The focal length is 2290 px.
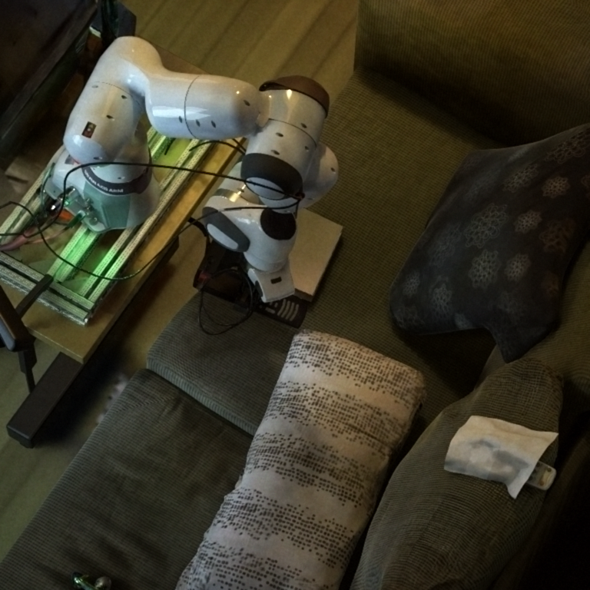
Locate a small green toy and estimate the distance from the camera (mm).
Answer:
[77, 581], 4254 mm

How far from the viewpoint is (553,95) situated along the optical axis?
456.6cm

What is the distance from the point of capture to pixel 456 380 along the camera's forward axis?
177.69 inches

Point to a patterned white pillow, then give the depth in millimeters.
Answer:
(286, 523), 4188 millimeters

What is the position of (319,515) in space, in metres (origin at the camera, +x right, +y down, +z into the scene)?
(0.046, 0.405, 4.202)

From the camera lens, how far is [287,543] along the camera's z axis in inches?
164.33

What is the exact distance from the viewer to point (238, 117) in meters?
3.811

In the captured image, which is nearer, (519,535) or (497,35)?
(519,535)

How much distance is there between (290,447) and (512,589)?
0.500 meters

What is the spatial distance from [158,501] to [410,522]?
598 mm

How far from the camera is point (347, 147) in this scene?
4730 mm

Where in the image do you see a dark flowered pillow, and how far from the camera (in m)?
[459,281], 4.378 m

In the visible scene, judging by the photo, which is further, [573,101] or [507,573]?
[573,101]

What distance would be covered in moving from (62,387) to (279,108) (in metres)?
1.246

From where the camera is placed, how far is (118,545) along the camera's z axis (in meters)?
4.339

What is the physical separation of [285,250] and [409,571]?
0.665 m

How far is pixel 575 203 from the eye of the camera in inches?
170.39

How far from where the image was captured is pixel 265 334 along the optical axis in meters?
4.527

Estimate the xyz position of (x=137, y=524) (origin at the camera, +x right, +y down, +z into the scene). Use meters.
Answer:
(-0.300, 0.436, 4.360)

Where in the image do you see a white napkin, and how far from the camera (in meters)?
(487, 461), 3.982 meters

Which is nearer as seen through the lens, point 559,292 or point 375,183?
point 559,292
